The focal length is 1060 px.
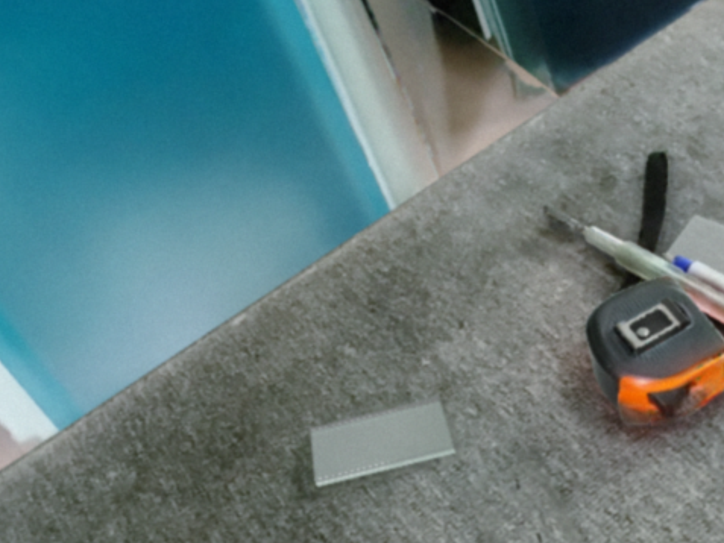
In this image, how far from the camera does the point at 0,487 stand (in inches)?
23.97

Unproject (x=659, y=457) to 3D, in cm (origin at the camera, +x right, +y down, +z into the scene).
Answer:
(14.3, 8.9, 50.2)

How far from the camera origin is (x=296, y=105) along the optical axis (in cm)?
150.8

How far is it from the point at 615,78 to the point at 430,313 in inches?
8.36

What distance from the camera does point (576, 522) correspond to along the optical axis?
494 millimetres

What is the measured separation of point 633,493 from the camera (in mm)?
495

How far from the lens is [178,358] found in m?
0.632

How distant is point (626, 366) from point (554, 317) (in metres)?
0.079

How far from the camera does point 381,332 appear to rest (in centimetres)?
60.1

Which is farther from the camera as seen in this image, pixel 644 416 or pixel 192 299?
pixel 192 299

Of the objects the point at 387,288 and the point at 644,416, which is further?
the point at 387,288

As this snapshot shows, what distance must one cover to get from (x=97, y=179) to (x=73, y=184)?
0.032 metres

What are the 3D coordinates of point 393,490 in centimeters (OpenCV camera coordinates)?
(1.6, 11.0, 53.4)

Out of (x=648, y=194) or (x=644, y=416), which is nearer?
(x=644, y=416)

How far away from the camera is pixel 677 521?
1.574ft

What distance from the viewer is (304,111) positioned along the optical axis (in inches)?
59.76

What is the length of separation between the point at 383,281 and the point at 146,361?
1.019 m
